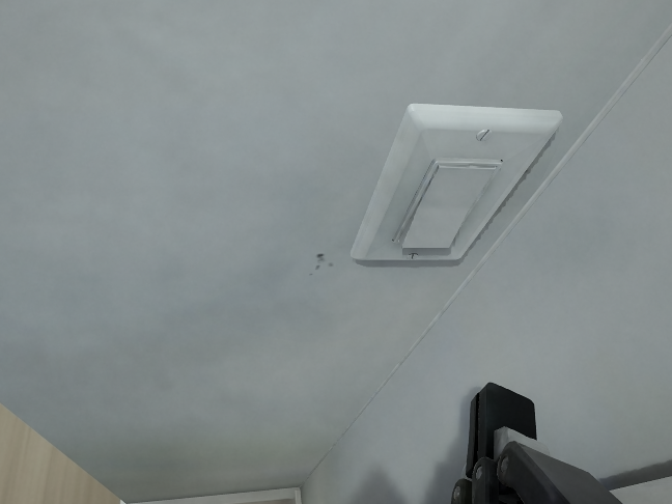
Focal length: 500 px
Which is farther away in this picture, point (x=430, y=444) or the light switch near (x=434, y=215)? Return JSON.
Answer: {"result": "point (x=430, y=444)"}
Is it the case that point (x=72, y=183) is closer to the camera than point (x=344, y=324)? Return JSON.
Answer: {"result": true}
How far off is point (x=124, y=360) from whoever took this picture? (Unit: centimetres) Return JSON.
Answer: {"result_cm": 38.7}
Compare the depth of point (x=374, y=74) and point (x=294, y=235). Which is farther? Return JSON.
Answer: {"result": "point (x=294, y=235)"}
How much distance separates the camera from point (x=11, y=329)? (Unit: centimetres) Return JSON.
Answer: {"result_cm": 32.0}
